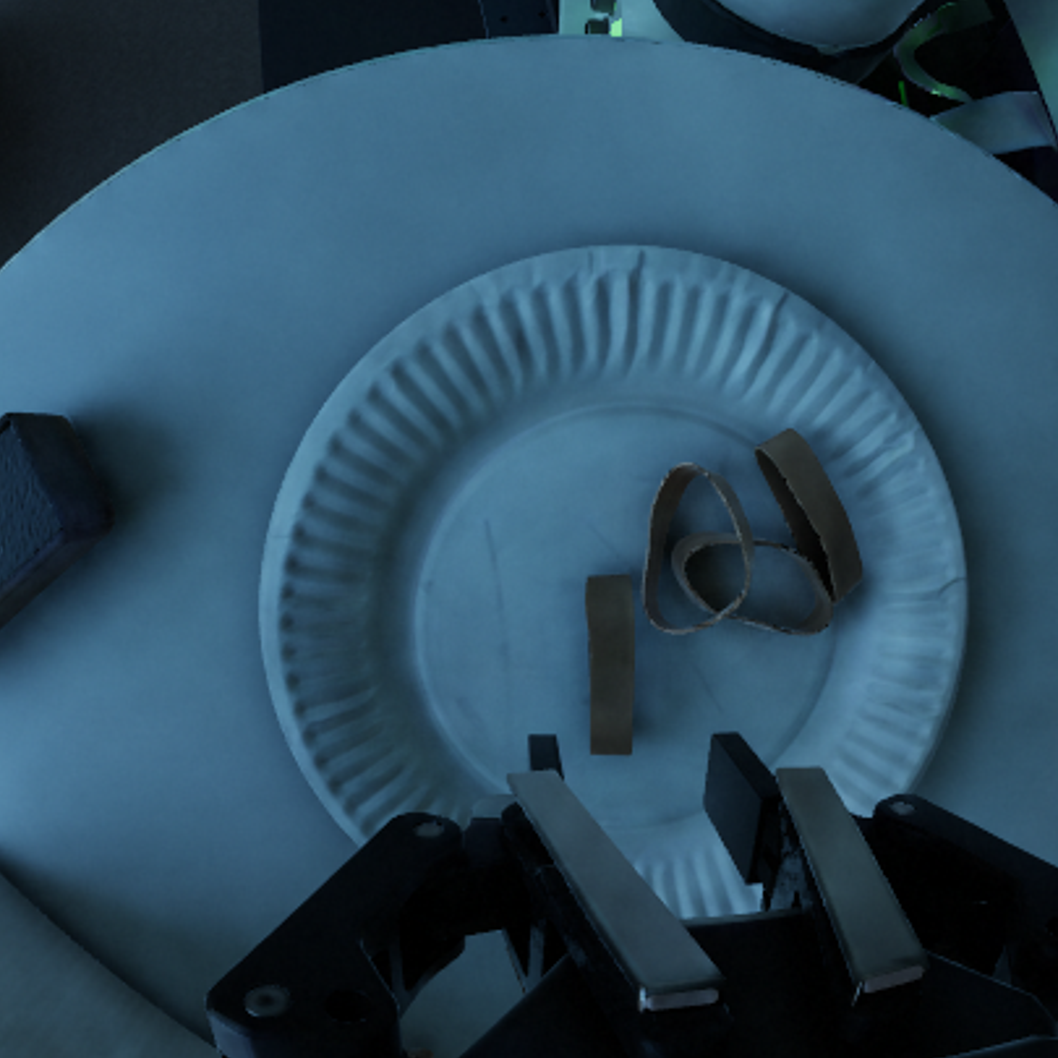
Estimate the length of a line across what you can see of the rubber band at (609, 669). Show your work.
Actual span ≈ 5.5 cm
Edge pixels: (609, 574), (609, 754)
Span in pixels = 754 − 574 = 180 px
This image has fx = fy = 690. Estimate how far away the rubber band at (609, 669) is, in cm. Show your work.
Distance from the camera = focal length × actual span ÷ span in pixels = 690 × 5.5 ÷ 180 = 21.1 cm
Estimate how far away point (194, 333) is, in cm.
20.0
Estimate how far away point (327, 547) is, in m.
0.195
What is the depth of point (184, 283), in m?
0.197
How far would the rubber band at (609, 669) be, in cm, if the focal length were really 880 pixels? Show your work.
Distance from the camera = focal length × actual span ÷ span in pixels = 880 × 5.5 ÷ 180 = 26.9 cm
